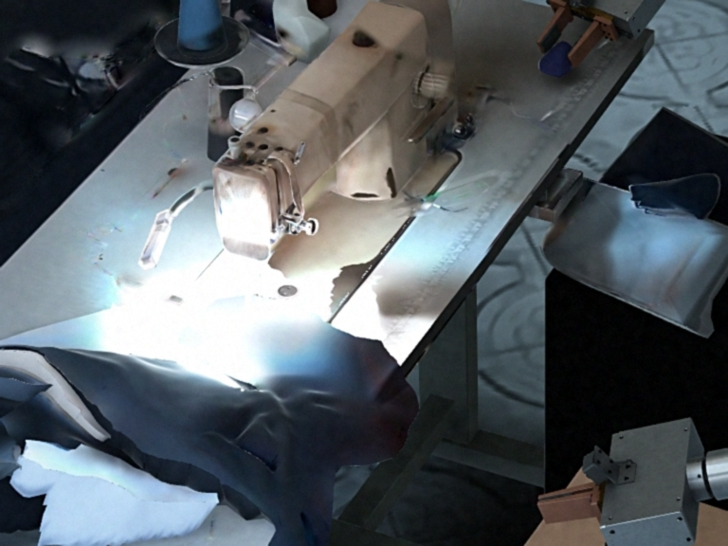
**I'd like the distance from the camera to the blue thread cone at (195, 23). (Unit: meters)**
3.70 meters

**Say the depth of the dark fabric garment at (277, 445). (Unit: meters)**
3.23 meters

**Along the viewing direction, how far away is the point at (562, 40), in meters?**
3.95 meters

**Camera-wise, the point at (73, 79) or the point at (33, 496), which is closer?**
the point at (33, 496)

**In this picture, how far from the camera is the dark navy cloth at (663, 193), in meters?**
3.70 meters

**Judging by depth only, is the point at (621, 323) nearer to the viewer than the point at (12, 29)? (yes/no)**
yes

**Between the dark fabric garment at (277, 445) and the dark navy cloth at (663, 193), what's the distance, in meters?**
0.72 meters

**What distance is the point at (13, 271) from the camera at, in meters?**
3.57 meters

